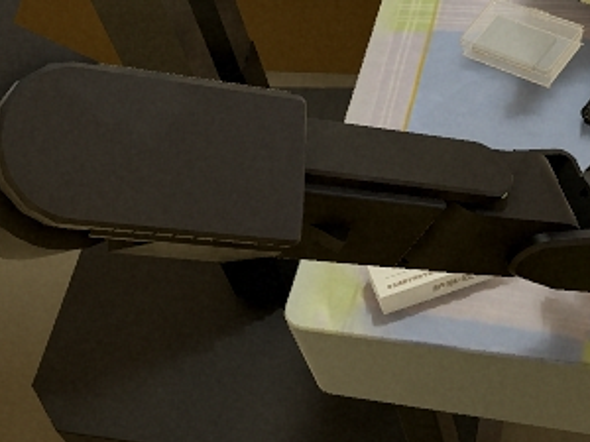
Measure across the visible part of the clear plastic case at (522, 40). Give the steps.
Physical size ~ 8.9 cm
Edge pixels: (472, 21), (571, 58)
Size in the image = sqrt((571 - 472)**2 + (58 - 21)**2) = 106 px
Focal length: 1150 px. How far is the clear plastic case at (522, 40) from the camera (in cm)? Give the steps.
Depth = focal length * physical size / size in the image = 1150 * 8.9 / 106 = 96.6 cm
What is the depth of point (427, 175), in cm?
65.1
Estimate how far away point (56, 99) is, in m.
0.550
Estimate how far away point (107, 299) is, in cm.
163.9
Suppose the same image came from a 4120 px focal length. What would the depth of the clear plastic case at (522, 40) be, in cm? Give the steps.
Depth = focal length * physical size / size in the image = 4120 * 8.9 / 106 = 345.9 cm
